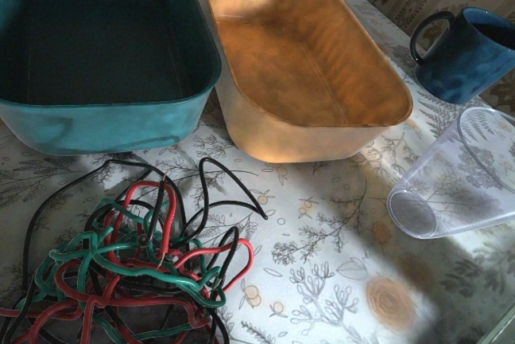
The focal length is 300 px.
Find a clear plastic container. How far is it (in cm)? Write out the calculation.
Position in the image: (487, 153)
Endpoints: (459, 113), (459, 233)
Size in the image = 233 − 113 = 120 px
Actual size ≈ 8.9 cm
Distance = focal length × actual size / size in the image = 300 × 8.9 / 120 = 22.2 cm
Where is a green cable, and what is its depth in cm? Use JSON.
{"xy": [81, 275], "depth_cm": 13.5}
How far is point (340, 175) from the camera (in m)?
0.278
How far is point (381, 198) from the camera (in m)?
0.273
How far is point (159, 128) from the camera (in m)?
0.213
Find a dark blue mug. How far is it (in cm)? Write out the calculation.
Position in the image: (477, 40)
Endpoints: (438, 11), (492, 84)
Size in the image = √((492 − 438)² + (84 − 11)²) = 91 px
Actual size ≈ 10.9 cm
Distance = focal length × actual size / size in the image = 300 × 10.9 / 91 = 35.9 cm
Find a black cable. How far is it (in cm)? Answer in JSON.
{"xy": [6, 334], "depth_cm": 14.0}
